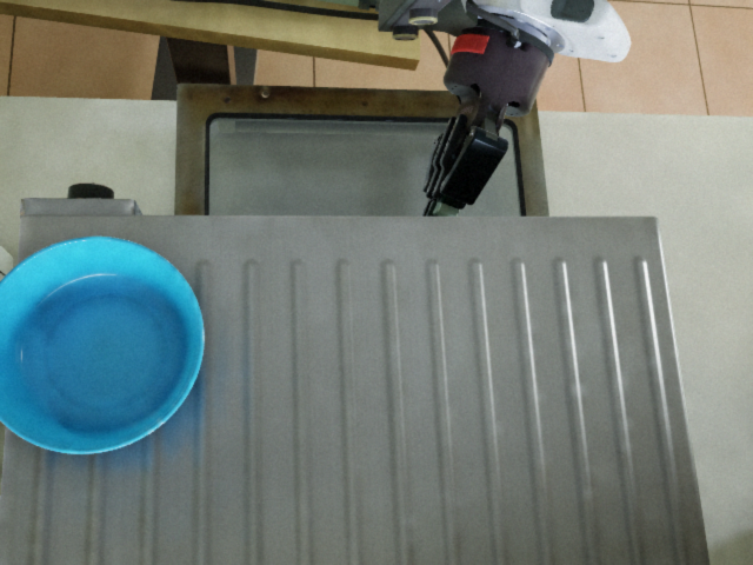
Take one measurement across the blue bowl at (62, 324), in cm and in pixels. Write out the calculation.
True size ≈ 11.5 cm
Edge pixels: (102, 236), (102, 451)
Size in pixels = 451 - 236 = 215 px
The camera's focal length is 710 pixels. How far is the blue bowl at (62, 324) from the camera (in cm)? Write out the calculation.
Distance from the camera = focal length * true size / size in pixels = 710 * 11.5 / 215 = 38.0 cm
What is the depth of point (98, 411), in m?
0.401
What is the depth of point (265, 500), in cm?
40.8
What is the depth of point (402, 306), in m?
0.449
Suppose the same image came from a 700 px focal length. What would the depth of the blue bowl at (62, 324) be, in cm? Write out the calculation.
Distance from the camera = focal length * true size / size in pixels = 700 * 11.5 / 215 = 37.4 cm
